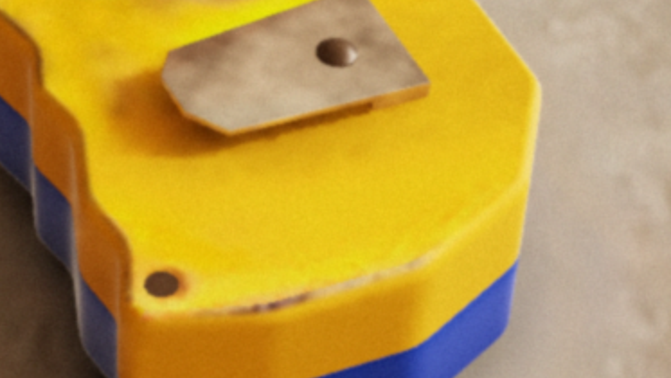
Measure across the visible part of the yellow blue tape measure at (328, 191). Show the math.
Real span ≈ 7.3 cm
Edges: (36, 228), (532, 166)
Span in pixels = √((532 - 36)² + (228 - 166)²) = 500 px
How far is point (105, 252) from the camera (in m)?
0.368
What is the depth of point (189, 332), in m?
0.355
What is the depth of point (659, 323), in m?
0.398
